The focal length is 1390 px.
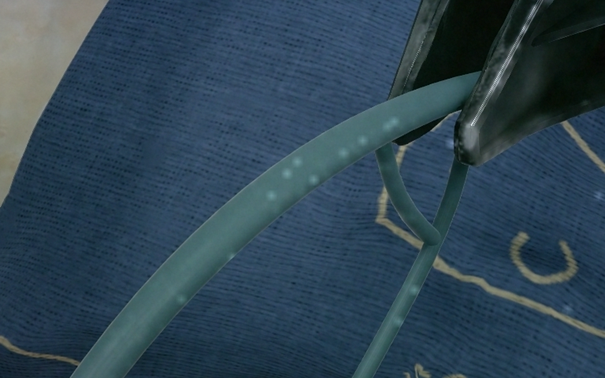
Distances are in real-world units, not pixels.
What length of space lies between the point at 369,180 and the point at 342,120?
3.7 cm

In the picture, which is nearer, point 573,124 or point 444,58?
point 444,58

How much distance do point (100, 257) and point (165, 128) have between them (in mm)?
71

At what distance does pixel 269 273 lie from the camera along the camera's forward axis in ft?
2.091

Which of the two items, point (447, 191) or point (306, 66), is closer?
point (447, 191)

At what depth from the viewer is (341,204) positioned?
62.8 centimetres

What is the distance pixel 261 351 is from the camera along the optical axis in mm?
652

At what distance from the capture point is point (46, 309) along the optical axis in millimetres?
676

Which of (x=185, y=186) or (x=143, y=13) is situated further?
(x=143, y=13)

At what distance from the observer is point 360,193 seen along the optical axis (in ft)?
2.041

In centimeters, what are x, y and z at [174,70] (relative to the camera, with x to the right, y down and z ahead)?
(-6.5, -6.0, 70.3)

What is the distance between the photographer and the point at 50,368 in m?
0.689

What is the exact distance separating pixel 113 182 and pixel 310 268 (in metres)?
0.123

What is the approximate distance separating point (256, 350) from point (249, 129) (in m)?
0.105

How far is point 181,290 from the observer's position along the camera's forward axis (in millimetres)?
267

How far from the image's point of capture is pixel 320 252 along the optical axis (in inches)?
24.80

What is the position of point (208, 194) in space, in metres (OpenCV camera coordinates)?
(-0.045, 0.003, 0.660)
